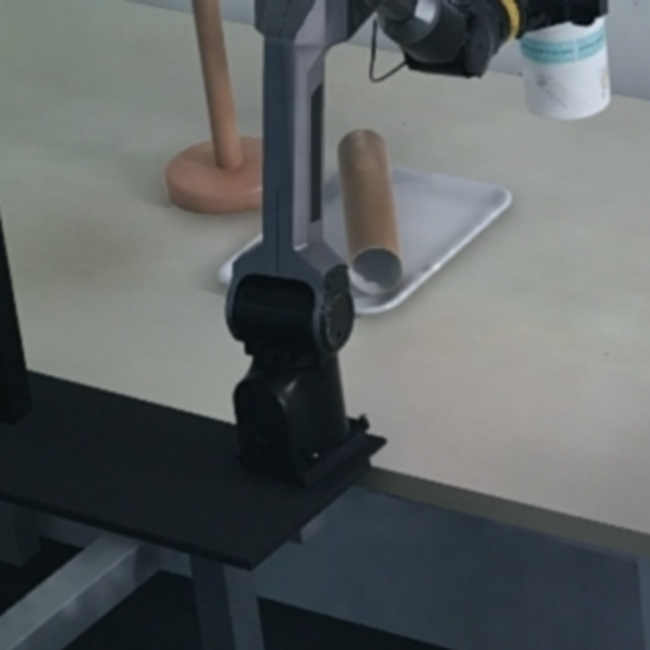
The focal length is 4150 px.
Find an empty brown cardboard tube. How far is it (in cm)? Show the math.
Pixel: (356, 152)
Edges: (343, 214), (395, 208)
Span in pixels = √((395 − 343)² + (214 − 208)²) = 52 px
Physical span ≈ 4.9 cm
Depth = focal length × physical span ÷ span in pixels = 4150 × 4.9 ÷ 52 = 391.1 cm
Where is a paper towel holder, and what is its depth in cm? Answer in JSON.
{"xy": [210, 172], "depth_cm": 404.5}
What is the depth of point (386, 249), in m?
3.804
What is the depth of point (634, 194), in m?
3.973
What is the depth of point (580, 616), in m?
4.546
